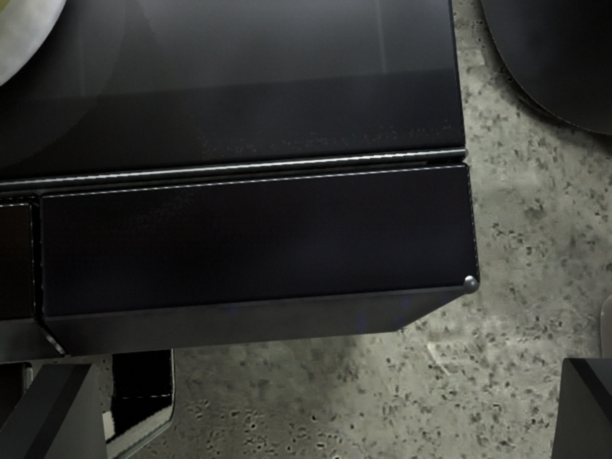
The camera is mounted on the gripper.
The surface at (x=112, y=192) is at a depth of 14 centimetres.
The surface at (x=570, y=162) is at a depth of 43 centimetres.
The surface at (x=34, y=200) is at a depth of 15 centimetres.
